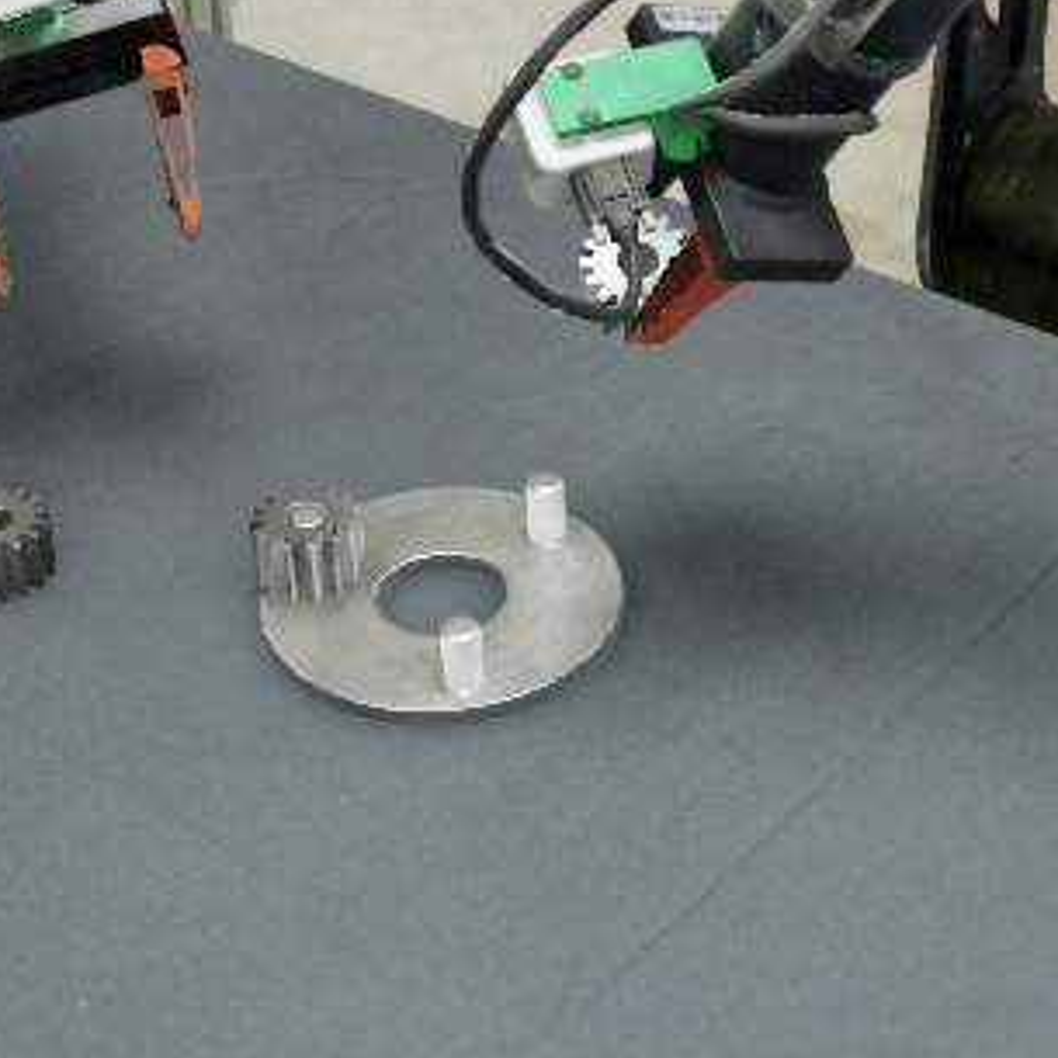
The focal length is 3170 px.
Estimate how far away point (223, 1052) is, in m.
1.017
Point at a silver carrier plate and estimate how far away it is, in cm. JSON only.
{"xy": [560, 587], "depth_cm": 119.6}
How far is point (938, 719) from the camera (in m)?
1.129
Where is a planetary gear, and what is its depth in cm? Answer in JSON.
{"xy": [286, 570], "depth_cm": 120.0}
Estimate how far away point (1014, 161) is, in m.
1.680
